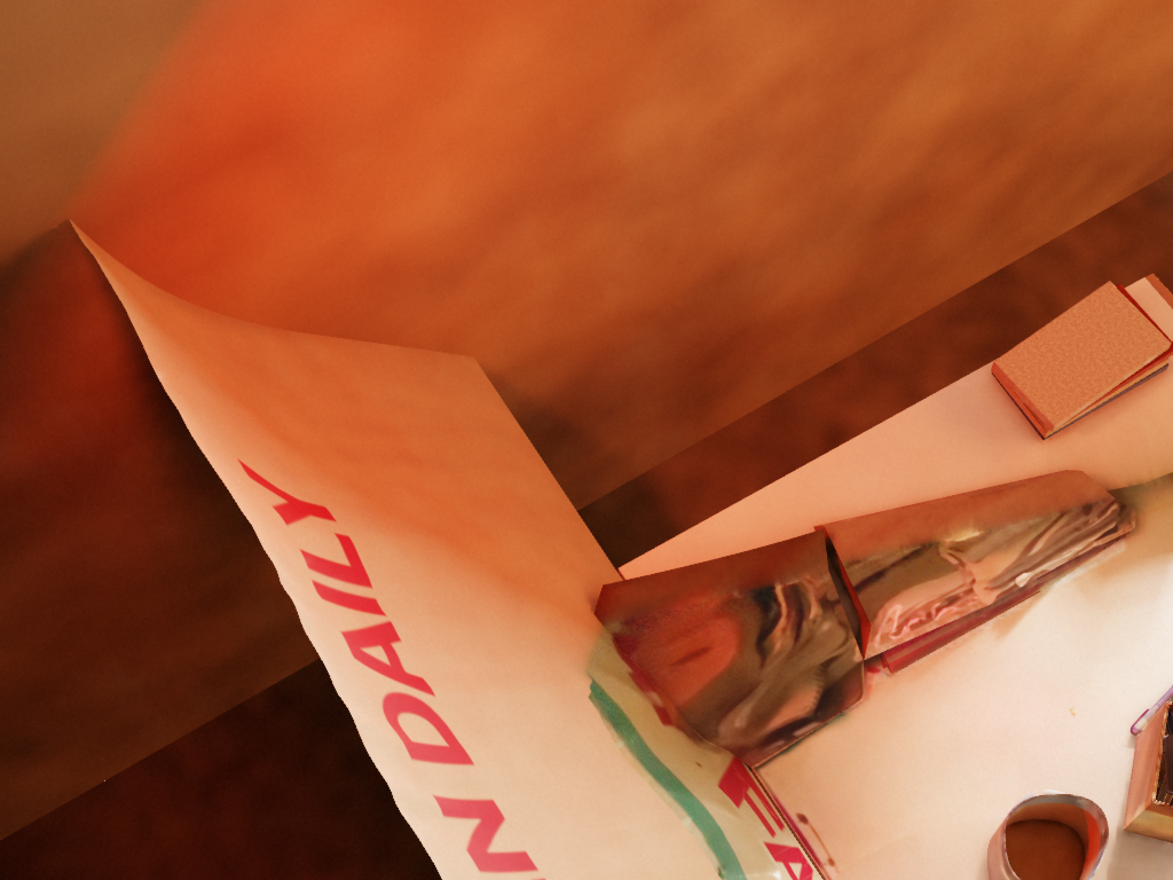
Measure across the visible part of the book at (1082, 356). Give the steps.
Real size ≈ 12.7 cm
Edges: (1055, 318), (1107, 391)
Size in the image = √((1107 − 1055)² + (391 − 318)²) = 90 px
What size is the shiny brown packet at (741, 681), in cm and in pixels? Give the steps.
Real size ≈ 26.5 cm
Edges: (705, 561), (765, 758)
Size in the image = √((765 − 705)² + (758 − 561)²) = 206 px
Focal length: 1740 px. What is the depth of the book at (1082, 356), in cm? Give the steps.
Depth = focal length × real size / size in the image = 1740 × 12.7 / 90 = 245.5 cm
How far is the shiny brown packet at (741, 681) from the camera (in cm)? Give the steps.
Depth = focal length × real size / size in the image = 1740 × 26.5 / 206 = 223.8 cm
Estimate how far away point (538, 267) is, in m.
2.418
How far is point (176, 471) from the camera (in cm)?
234.7
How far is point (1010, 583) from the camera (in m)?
2.304
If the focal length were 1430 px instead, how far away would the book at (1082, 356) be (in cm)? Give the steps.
Depth = focal length × real size / size in the image = 1430 × 12.7 / 90 = 201.8 cm
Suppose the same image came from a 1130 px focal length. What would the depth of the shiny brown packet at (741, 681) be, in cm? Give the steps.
Depth = focal length × real size / size in the image = 1130 × 26.5 / 206 = 145.4 cm
